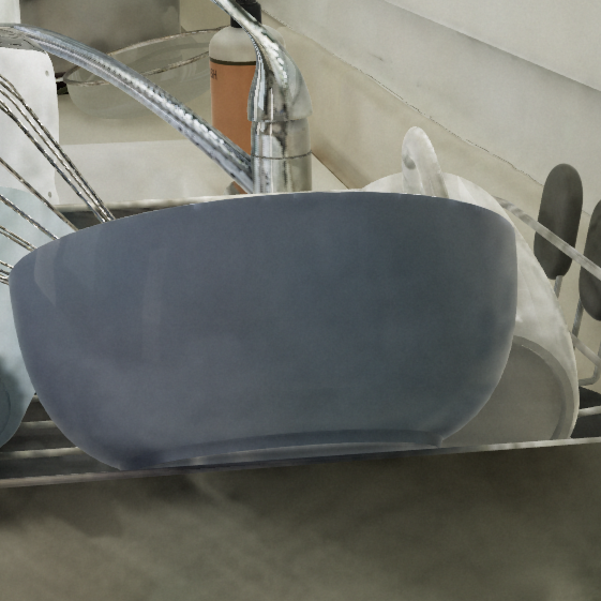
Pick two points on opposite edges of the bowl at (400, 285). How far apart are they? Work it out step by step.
Physical size ≈ 15.2 cm
Edges: (19, 345), (516, 309)
Apparent size = √((516 - 19)² + (345 - 309)²) = 498 px
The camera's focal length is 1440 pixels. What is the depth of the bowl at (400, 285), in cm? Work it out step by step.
Depth = focal length × physical size / apparent size = 1440 × 15.2 / 498 = 44.0 cm
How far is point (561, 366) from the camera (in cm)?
52.7
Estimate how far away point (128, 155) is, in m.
1.316
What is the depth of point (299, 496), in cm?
43.2
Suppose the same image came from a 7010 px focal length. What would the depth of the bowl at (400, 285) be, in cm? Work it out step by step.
Depth = focal length × physical size / apparent size = 7010 × 15.2 / 498 = 214.0 cm
